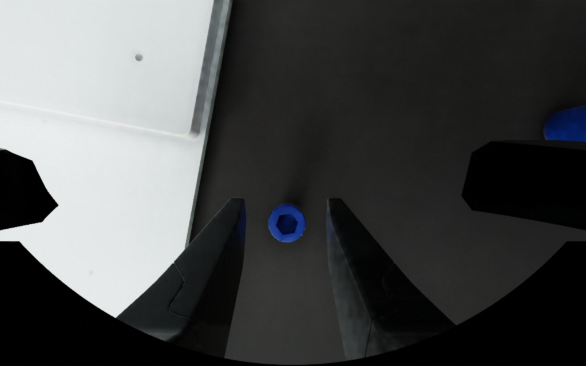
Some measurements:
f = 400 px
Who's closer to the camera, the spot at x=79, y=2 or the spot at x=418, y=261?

the spot at x=79, y=2

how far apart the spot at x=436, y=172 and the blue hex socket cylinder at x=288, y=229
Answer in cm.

approx. 6.8 cm

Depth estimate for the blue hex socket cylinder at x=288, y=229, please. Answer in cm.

approx. 14.2 cm

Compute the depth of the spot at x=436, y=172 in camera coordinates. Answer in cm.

approx. 16.5 cm

